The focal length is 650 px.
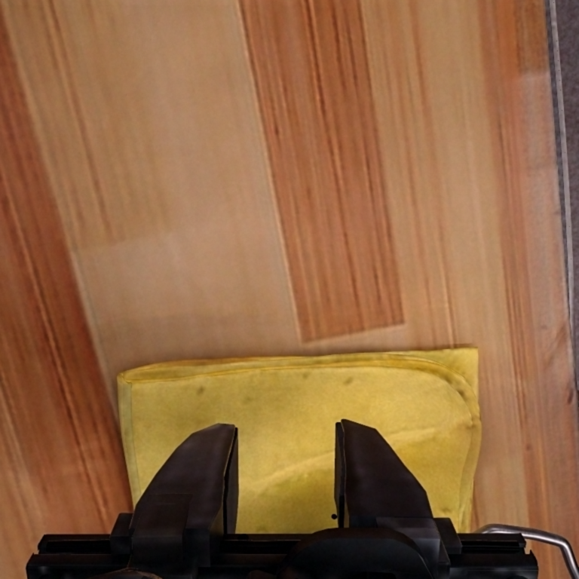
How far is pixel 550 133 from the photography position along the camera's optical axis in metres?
0.181

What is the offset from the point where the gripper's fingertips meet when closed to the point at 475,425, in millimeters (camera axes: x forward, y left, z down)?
(23, -57, -3)

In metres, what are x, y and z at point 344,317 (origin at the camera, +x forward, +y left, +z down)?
(0.192, -0.016, 0.008)

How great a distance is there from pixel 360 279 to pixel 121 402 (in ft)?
0.255

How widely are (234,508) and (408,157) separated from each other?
0.339 feet

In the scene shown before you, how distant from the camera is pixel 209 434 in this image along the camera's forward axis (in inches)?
6.45

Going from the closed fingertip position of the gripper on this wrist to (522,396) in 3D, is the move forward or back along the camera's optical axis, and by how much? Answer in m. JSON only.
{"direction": "forward", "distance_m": 0.028}

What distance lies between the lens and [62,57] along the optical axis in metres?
0.170

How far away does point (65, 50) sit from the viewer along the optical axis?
0.556 feet

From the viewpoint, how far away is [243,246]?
7.29 inches

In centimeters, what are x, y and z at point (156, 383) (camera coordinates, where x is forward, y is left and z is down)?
(18.6, 3.8, 2.7)

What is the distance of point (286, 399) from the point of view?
0.190 metres

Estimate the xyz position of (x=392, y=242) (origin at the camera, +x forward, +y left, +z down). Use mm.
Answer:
(187, -30, -14)

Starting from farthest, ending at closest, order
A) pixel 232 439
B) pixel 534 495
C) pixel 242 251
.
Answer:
pixel 534 495 > pixel 242 251 > pixel 232 439

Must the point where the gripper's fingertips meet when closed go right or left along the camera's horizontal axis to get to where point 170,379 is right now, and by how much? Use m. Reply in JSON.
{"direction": "left", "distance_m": 0.033}

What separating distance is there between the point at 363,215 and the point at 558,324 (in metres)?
0.068

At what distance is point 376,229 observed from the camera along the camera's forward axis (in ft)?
0.609

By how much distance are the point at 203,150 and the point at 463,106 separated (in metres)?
0.072

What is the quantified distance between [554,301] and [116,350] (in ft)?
0.428

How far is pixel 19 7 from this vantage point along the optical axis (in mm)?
166

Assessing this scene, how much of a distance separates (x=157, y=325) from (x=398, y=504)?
91 millimetres

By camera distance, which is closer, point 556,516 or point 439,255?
point 439,255

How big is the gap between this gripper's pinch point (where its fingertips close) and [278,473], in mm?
29

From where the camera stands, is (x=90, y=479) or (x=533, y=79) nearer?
(x=533, y=79)

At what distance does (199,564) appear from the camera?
4.96 inches

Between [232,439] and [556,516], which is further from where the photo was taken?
[556,516]

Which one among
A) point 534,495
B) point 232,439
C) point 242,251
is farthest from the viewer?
point 534,495
